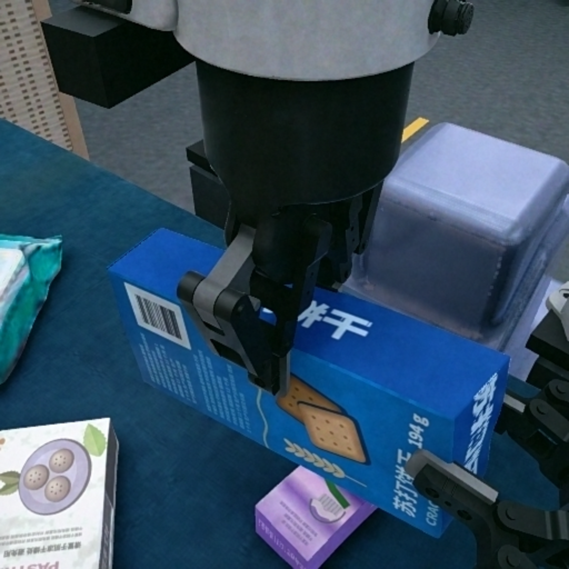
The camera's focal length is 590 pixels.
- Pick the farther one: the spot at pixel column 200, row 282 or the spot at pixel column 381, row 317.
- The spot at pixel column 381, row 317
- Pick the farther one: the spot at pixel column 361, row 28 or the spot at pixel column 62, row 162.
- The spot at pixel column 62, row 162
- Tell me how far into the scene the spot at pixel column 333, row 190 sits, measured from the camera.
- 20 cm
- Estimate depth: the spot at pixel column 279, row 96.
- 17 cm
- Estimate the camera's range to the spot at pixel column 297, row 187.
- 20 cm
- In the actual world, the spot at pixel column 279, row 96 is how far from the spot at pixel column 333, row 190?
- 4 cm
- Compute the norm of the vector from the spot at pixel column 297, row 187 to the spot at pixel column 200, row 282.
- 5 cm
